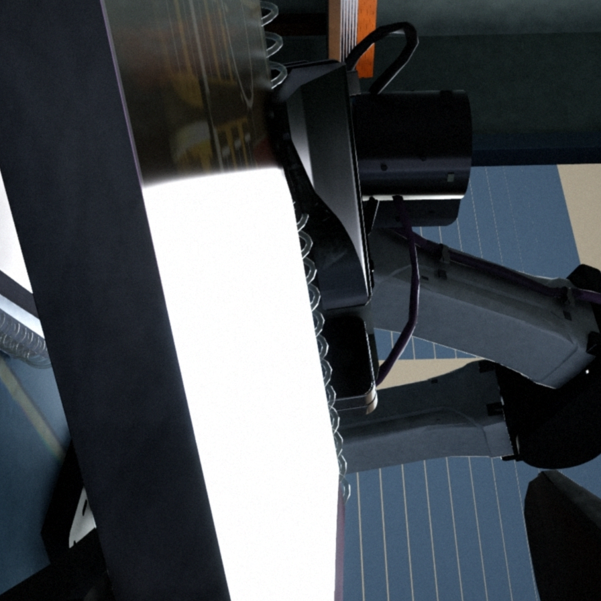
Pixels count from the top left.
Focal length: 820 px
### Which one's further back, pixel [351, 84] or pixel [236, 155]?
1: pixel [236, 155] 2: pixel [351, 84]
2: pixel [351, 84]

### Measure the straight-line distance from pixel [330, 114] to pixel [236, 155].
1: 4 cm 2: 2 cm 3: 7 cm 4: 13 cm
4: 13 cm

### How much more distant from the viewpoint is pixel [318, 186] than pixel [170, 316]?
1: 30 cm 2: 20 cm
2: 20 cm

